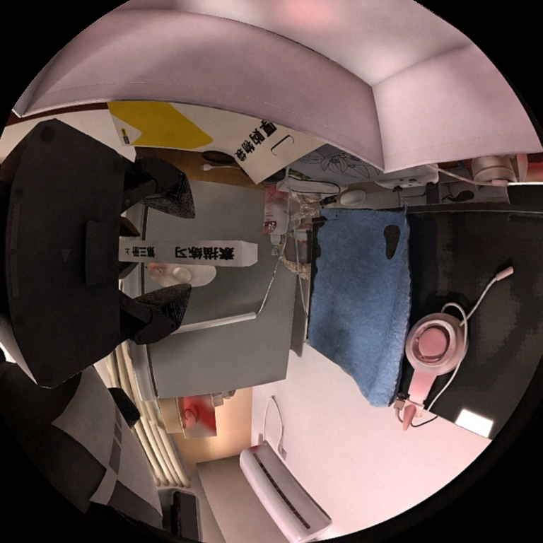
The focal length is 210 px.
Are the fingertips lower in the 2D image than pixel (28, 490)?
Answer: no
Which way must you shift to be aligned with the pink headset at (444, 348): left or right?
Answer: right
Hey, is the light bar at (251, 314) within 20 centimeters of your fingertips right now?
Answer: no
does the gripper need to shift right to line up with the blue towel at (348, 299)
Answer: yes
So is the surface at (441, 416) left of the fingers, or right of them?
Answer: right
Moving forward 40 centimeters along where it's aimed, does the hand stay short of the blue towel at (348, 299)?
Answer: no
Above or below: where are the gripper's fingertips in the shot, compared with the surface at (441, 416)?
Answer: above
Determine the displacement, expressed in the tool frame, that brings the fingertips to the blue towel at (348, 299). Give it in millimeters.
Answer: 219 millimeters to the right, then 93 millimeters down, then 216 millimeters forward
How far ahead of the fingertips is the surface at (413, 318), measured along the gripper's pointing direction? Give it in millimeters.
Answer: 105 millimeters
